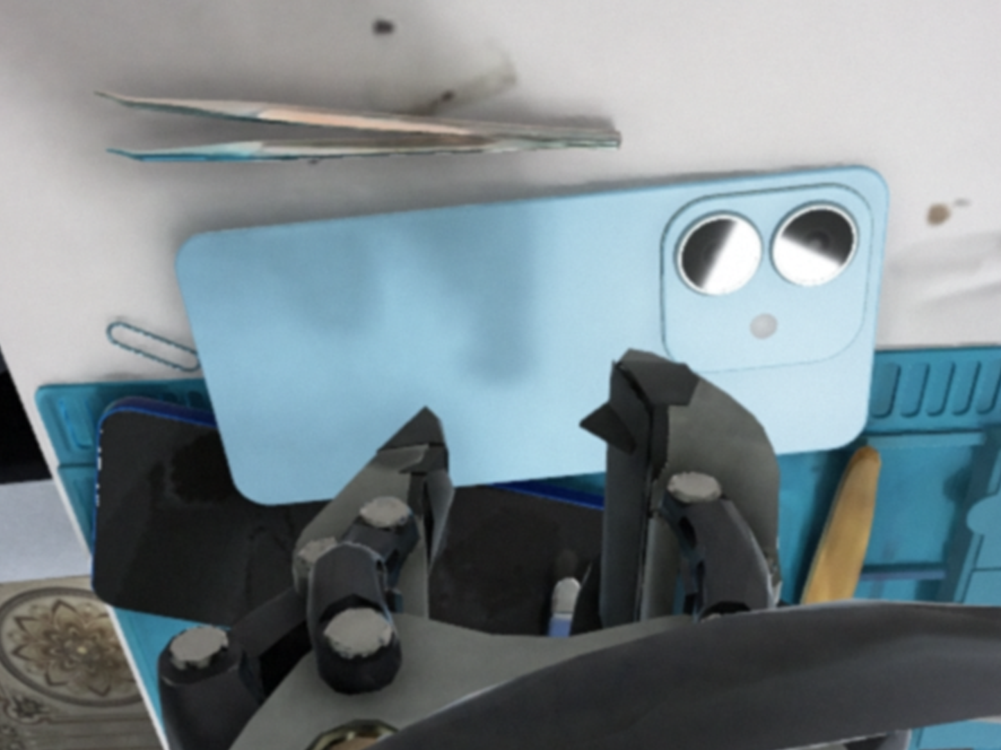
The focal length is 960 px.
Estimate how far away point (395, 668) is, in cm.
11.1
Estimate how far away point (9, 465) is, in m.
0.742
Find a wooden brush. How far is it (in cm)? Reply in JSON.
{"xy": [829, 560], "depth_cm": 26.7}
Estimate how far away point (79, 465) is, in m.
0.260
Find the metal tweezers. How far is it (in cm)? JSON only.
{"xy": [268, 151], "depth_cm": 20.5}
